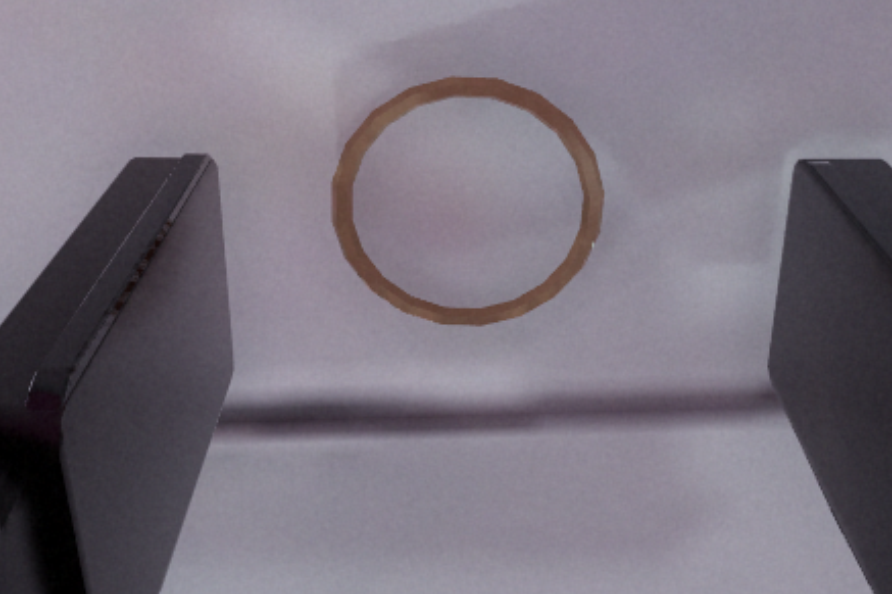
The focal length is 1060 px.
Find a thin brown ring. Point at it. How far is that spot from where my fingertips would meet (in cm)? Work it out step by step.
Where the fingertips would meet: pixel (499, 252), depth ≈ 9.4 cm
Thin brown ring: pixel (584, 158), depth ≈ 9.7 cm
Forward = object depth − fingertip depth = 9.7 − 9.4 = 0.3 cm
Right of the fingertips ≈ 0.8 cm
Down from the fingertips ≈ -0.8 cm
Total distance = √(forward² + right² + down²) = √(0.3² + 0.8² + (-0.8)²) = 1.2 cm
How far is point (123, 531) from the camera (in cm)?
6.2
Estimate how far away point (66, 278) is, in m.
0.066
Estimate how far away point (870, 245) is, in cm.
7.1
